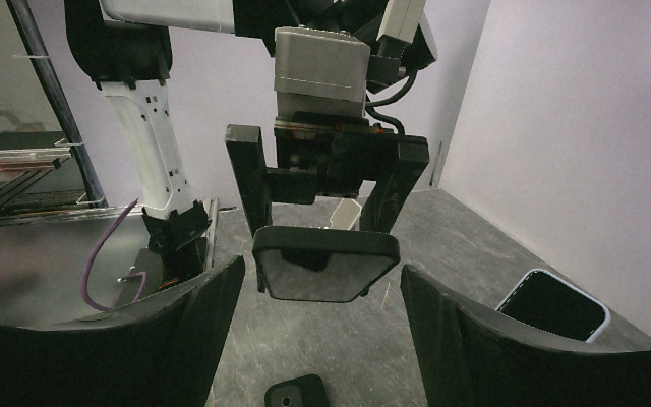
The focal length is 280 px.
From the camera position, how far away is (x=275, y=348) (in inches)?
16.39

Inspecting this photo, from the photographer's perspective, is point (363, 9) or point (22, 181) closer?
point (363, 9)

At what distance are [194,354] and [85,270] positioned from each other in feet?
1.308

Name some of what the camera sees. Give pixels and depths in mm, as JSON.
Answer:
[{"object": "black phone", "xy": [282, 259], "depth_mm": 146}]

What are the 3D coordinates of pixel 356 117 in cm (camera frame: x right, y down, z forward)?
(2.0, -5.5, 18.0)

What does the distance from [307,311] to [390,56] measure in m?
0.432

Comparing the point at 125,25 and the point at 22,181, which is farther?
the point at 22,181

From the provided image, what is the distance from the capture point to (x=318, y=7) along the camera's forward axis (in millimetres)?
238

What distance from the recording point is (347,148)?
0.183 m

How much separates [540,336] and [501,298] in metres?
0.549

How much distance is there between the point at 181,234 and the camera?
0.444 meters

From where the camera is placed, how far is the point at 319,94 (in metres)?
0.125

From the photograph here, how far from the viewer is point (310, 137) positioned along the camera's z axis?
0.184m

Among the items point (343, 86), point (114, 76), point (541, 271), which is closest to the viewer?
point (343, 86)

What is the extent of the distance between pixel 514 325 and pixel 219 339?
10.9cm

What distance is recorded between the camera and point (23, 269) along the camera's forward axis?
1.736ft

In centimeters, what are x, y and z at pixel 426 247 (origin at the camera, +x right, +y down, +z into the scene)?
(23.5, 10.3, 64.5)

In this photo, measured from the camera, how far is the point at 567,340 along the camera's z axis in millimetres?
65
